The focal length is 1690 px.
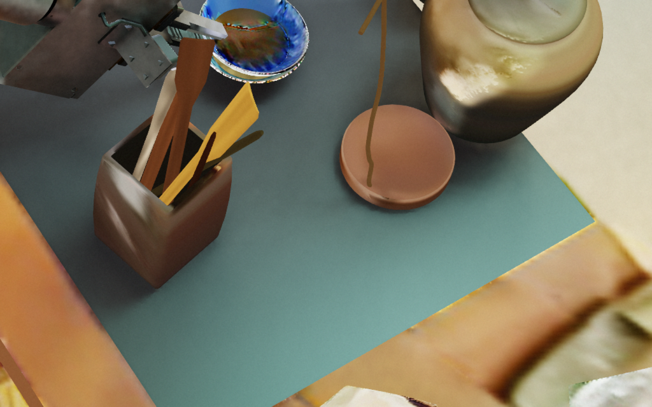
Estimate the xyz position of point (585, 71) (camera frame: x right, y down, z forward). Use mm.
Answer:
(183, -93, 1188)

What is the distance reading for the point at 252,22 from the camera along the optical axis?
50.52 inches

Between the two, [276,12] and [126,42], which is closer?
[126,42]

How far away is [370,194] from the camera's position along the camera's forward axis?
1230 mm

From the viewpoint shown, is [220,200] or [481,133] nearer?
[220,200]

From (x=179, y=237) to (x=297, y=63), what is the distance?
0.631 ft

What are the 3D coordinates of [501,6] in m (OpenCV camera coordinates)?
(0.121, -0.136, 1.163)

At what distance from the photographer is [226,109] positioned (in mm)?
1103

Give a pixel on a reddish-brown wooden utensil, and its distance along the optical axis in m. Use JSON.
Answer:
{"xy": [198, 56], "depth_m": 1.088}

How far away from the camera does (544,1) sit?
1.17 metres

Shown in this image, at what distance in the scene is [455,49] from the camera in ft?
3.85

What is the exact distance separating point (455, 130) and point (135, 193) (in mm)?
276

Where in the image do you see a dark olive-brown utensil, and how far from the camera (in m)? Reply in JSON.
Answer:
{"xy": [239, 147], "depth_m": 1.089}

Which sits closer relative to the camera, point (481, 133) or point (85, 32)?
point (85, 32)

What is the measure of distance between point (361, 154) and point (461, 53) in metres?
0.12

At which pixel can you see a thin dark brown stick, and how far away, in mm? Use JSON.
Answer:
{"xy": [207, 149], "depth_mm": 1066}

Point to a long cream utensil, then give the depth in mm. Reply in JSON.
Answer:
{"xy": [166, 102], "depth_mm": 1115}

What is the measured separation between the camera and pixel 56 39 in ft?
3.71

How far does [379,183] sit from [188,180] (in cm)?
16.4

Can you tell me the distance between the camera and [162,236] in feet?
3.66

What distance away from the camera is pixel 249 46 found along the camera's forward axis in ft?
4.16
